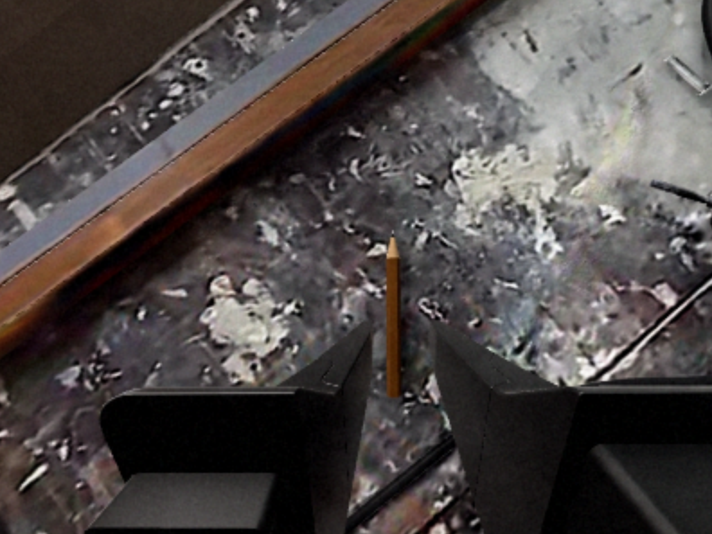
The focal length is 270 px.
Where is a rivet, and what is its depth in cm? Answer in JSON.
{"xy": [682, 69], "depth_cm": 14.5}
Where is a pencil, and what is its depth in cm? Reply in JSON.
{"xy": [392, 382], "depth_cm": 13.3}
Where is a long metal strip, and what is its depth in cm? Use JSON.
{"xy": [360, 51], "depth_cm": 13.1}
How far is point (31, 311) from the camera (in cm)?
12.8
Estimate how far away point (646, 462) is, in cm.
3.6
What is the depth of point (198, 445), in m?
0.039
